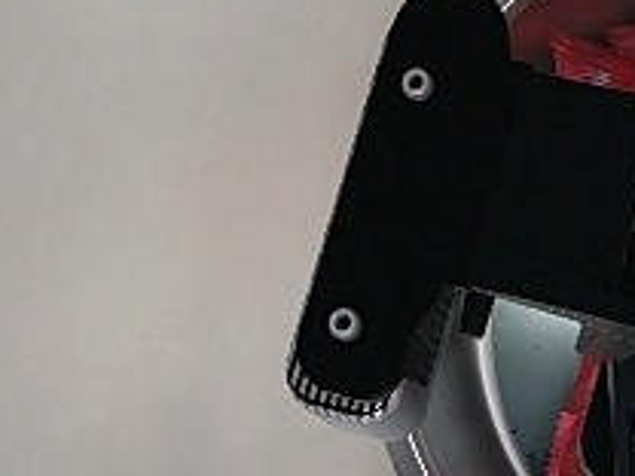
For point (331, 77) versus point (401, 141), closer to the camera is point (401, 141).
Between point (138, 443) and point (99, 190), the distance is 7 cm.
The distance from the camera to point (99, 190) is 64 cm.
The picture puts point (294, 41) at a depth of 65 cm.
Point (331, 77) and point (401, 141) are 23 cm apart.
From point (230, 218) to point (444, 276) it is 23 cm.
